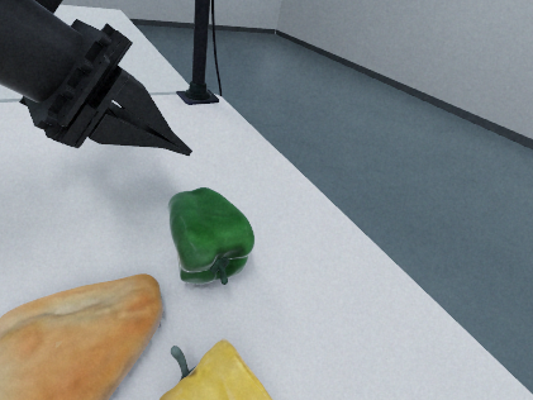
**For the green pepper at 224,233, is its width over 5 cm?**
yes

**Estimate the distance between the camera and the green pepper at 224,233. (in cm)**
22.3

